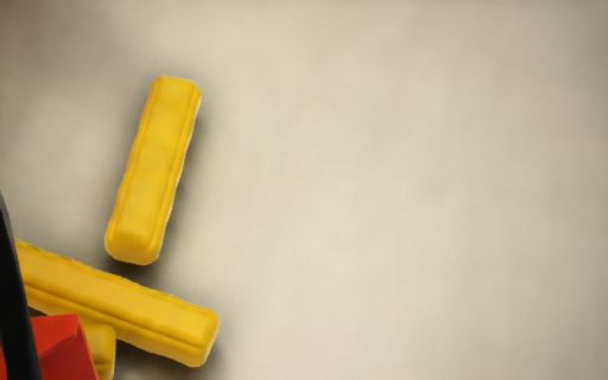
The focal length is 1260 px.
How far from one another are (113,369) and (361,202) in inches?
3.14

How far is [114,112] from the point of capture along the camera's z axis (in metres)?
0.326

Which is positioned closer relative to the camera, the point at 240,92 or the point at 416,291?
the point at 416,291

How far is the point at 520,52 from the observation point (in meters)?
0.356

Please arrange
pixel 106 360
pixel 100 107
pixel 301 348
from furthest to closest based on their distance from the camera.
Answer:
pixel 100 107 → pixel 301 348 → pixel 106 360

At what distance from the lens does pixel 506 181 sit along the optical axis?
32.9 cm

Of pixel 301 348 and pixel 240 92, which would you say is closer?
pixel 301 348

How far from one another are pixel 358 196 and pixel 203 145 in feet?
0.137

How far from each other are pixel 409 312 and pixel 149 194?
6.8cm

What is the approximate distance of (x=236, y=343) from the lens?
292mm

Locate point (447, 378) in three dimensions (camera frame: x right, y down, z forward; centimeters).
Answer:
(3.3, 4.4, 29.3)

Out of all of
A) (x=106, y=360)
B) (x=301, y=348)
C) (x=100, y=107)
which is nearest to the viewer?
(x=106, y=360)

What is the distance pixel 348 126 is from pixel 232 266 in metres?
0.054

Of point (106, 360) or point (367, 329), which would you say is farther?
point (367, 329)

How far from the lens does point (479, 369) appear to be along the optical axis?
29.6cm

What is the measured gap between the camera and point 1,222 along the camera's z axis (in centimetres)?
12.1

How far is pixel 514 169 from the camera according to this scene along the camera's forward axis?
0.332 m

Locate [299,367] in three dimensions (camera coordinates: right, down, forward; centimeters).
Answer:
(-0.1, 4.1, 29.0)

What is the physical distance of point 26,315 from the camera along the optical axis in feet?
0.400

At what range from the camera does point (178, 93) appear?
1.041 feet

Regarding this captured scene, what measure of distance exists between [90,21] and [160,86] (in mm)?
38

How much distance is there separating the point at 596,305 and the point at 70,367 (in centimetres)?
13.0

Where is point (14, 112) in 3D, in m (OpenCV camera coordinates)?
(-0.074, -0.020, 0.322)
